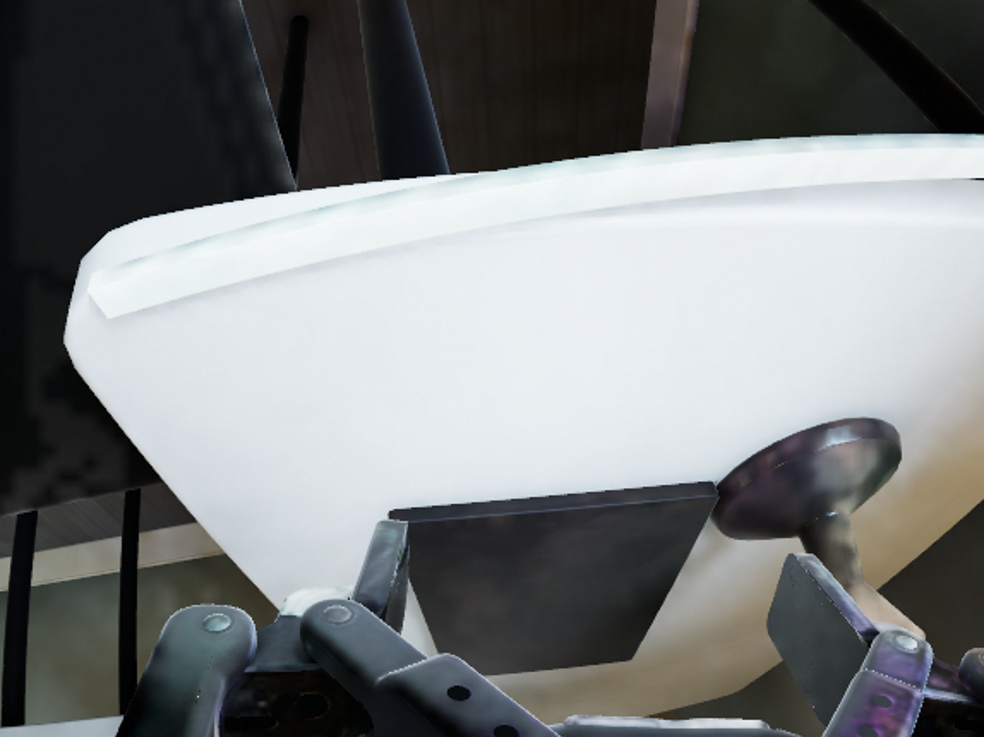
Tell me if the tool tip is pointed at the black rectangular panel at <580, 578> with no more than 0.045 meters of miss. True or false?
false
For the fingertips, which is closer: pixel <463, 446> or pixel <0, 503>?
Of pixel <463, 446> and pixel <0, 503>, the one the claw is nearest to is pixel <463, 446>.
Along the approach axis, how far is the black rectangular panel ahead of the jaws (metres)?
Along the tool axis, the black rectangular panel sits beyond the tool tip by 0.140 meters.
